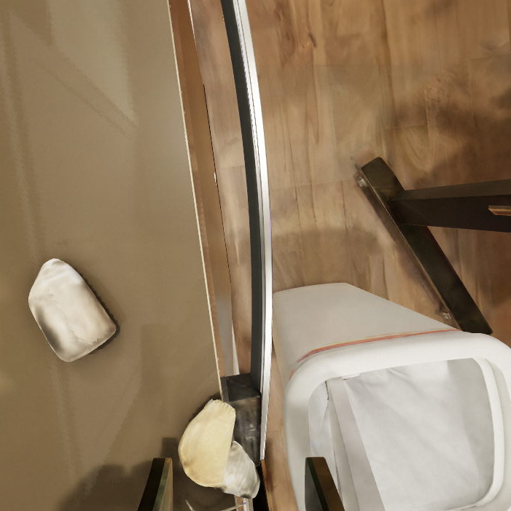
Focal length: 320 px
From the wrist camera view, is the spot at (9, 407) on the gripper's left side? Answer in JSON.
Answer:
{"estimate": true}
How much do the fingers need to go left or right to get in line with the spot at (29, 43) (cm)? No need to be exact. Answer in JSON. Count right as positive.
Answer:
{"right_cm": -8}
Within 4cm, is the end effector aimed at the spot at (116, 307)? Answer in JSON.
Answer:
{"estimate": false}
